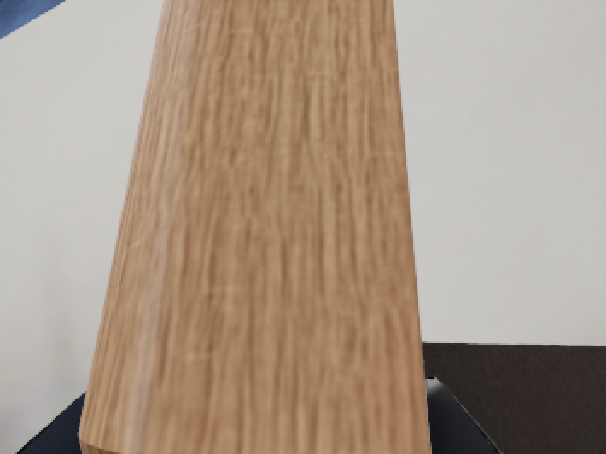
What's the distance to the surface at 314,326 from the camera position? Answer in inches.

I'd say 4 in.

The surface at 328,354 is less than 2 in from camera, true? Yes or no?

no

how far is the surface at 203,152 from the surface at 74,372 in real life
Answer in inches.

About 12 in, straight-line.

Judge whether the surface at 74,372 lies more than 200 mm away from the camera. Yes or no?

yes

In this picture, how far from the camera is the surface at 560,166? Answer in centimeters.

About 36 cm.

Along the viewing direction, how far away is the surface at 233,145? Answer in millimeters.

Roughly 108 mm.

